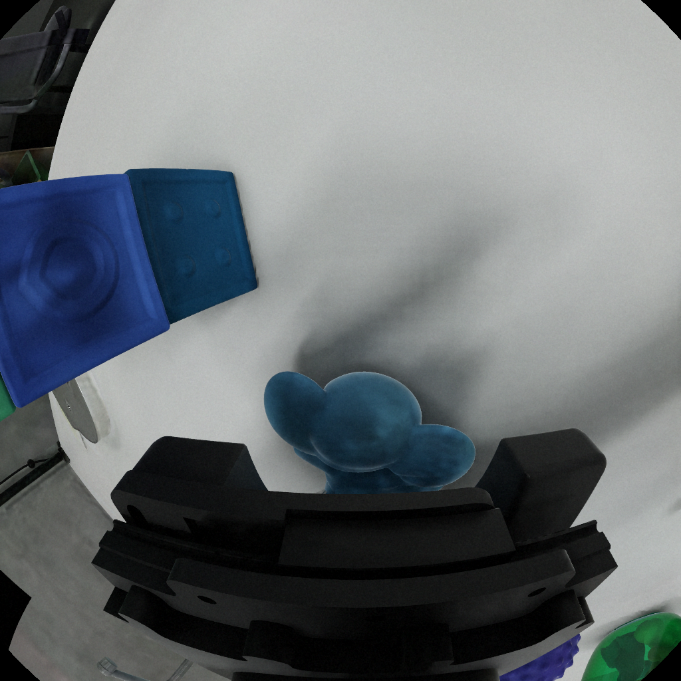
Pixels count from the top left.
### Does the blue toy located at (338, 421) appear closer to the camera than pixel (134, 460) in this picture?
yes

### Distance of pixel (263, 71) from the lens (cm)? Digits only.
9.5

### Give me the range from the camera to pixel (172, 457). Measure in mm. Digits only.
46

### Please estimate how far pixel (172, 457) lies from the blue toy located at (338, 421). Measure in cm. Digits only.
5.6

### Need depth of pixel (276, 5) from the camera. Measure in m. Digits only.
0.079

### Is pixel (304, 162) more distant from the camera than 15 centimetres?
no

